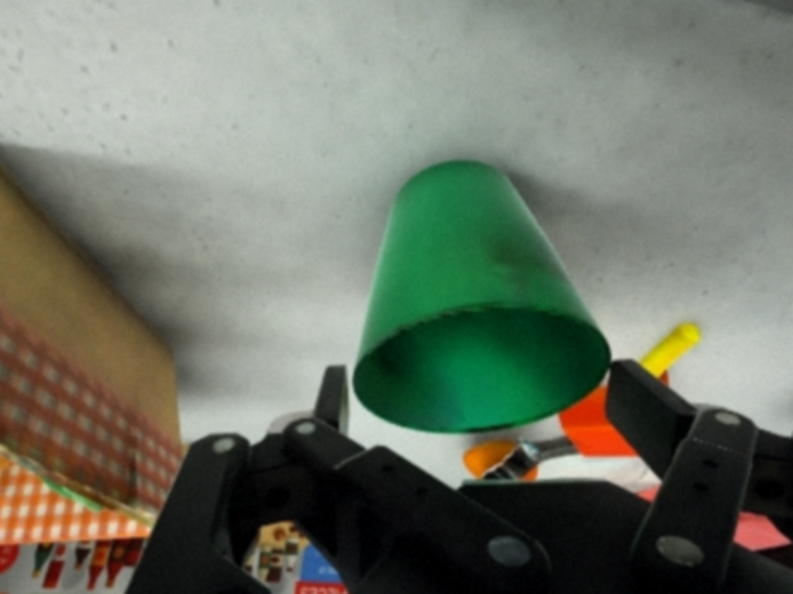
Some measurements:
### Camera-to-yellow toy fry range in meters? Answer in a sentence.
From the look of it, the yellow toy fry is 0.273 metres from the camera.

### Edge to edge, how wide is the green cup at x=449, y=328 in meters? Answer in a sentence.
The physical width of the green cup at x=449, y=328 comes out to 0.070 metres.

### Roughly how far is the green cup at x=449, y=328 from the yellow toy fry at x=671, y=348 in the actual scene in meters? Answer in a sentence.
From the green cup at x=449, y=328 to the yellow toy fry at x=671, y=348 it is 0.155 metres.

